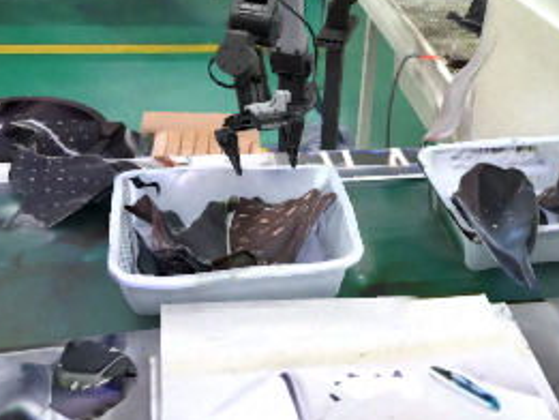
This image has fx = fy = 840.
Compute the depth of the surface at (463, 388) in camera coordinates. (Unit: m)
Answer: 1.21
depth of the surface at (97, 380)
(Unit: m)
Answer: 1.22
Pick the nearer of the surface at (270, 114) and the surface at (367, 43).
Answer: surface at (270, 114)
How much distance separates the camera from the surface at (195, 189)? (Unit: m)
Answer: 1.55
